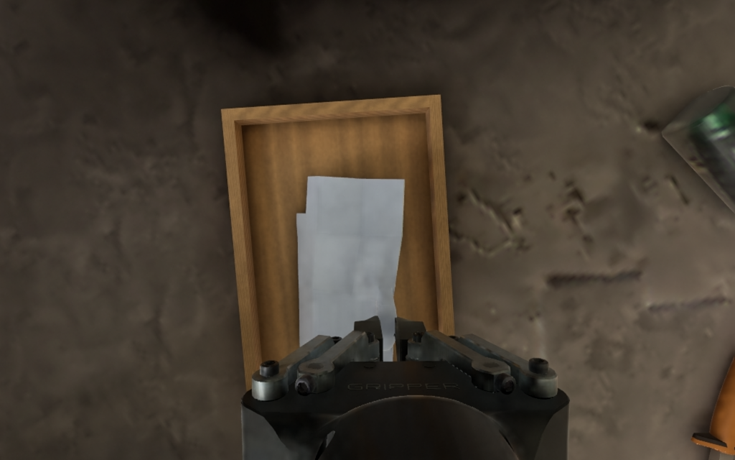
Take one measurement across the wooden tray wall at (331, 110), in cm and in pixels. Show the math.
Real span ≈ 13.4 cm
Opposite edges: (234, 117), (430, 103)
Span in the image = √((430 - 234)² + (117 - 103)²) = 196 px
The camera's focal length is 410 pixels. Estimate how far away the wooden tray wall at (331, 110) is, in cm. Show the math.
Distance from the camera = focal length · real span / span in the image = 410 · 13.4 / 196 = 28.0 cm
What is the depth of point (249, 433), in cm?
11.0
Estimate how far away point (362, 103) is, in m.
0.28
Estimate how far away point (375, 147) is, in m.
0.30
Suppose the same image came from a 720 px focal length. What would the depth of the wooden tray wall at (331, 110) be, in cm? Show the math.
Distance from the camera = focal length · real span / span in the image = 720 · 13.4 / 196 = 49.2 cm
